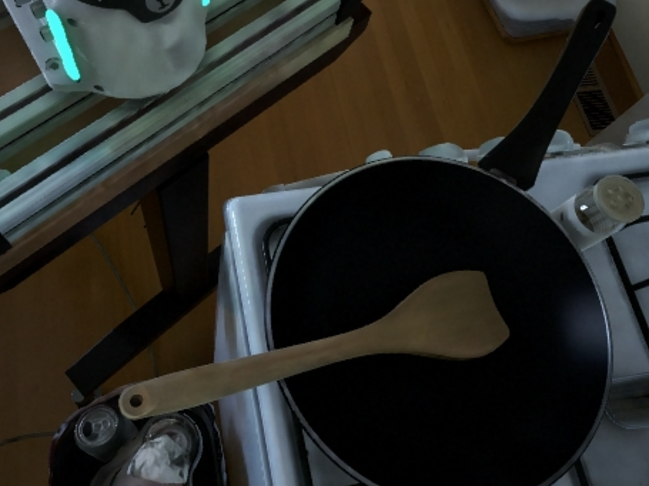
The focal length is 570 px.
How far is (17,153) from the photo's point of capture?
0.542 m

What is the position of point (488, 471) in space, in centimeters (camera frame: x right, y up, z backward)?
(11.7, -16.4, -42.5)

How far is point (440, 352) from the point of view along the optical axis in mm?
440

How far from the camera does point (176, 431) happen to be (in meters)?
0.676

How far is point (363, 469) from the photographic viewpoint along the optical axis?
393 millimetres

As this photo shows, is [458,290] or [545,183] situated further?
[545,183]

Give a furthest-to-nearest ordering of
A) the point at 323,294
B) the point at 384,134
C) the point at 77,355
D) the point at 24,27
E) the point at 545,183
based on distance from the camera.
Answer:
the point at 384,134
the point at 77,355
the point at 545,183
the point at 24,27
the point at 323,294

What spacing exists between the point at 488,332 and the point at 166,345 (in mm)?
1035

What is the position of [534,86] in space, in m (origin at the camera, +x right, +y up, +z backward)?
(0.666, 0.501, -1.863)

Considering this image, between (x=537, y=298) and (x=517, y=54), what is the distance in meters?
1.616

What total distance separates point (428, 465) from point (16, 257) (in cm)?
40.8

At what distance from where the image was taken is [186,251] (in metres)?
0.963

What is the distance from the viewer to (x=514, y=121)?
179.5 centimetres

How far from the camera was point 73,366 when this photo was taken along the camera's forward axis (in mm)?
1170

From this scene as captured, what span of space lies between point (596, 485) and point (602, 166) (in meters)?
0.308

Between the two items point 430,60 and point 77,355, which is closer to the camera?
point 77,355

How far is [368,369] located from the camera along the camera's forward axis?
0.455m
